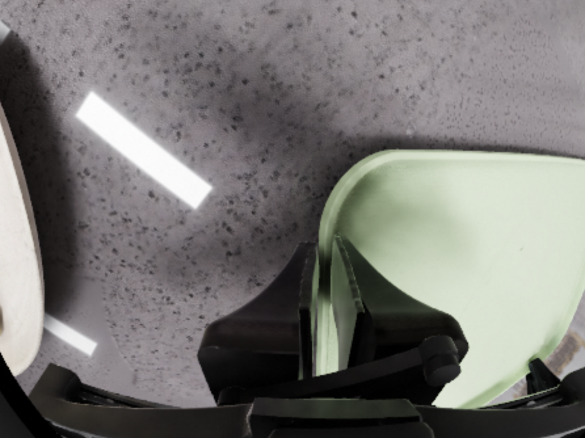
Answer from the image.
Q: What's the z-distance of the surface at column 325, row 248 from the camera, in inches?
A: 5 inches
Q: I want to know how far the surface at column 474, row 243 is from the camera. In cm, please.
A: 16 centimeters
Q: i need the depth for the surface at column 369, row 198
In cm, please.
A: 13 centimeters
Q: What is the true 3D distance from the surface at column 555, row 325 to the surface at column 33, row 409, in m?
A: 0.47 meters
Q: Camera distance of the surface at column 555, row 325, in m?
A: 0.28 meters
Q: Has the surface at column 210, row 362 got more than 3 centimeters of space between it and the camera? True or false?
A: True
